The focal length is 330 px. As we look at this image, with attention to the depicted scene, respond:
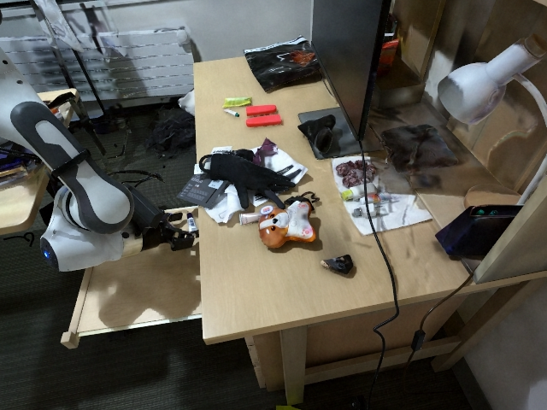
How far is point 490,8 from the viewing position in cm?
83.0

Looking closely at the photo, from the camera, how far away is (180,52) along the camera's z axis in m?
2.311

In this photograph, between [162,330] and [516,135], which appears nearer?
[516,135]

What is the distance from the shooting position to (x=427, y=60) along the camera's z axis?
108.5 cm

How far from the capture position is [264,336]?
836 mm

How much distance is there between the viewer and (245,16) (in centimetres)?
229.3

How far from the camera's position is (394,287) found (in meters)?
0.672

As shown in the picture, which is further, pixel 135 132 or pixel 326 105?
pixel 135 132

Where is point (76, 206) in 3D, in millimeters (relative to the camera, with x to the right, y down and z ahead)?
(-355, 2, 597)

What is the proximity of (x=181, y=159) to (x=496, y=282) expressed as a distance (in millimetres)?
1921

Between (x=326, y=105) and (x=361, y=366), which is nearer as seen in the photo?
(x=361, y=366)

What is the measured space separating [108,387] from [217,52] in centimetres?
216.9

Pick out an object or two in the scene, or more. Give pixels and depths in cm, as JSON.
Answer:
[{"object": "black glove", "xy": [231, 163], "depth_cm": 89.0}, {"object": "white paper sheet", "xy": [392, 213], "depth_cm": 81.8}, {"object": "purple brown scrunched fabric", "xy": [349, 176], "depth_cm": 89.2}, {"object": "black plastic bag", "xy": [267, 64], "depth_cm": 136.5}, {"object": "white desk lamp", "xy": [470, 106], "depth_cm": 65.4}]

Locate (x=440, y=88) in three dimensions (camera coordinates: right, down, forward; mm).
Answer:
(348, -243, 691)

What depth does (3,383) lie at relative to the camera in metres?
1.320

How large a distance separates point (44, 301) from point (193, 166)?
3.535 feet

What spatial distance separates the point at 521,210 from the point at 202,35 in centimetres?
233.7

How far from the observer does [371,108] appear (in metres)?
1.119
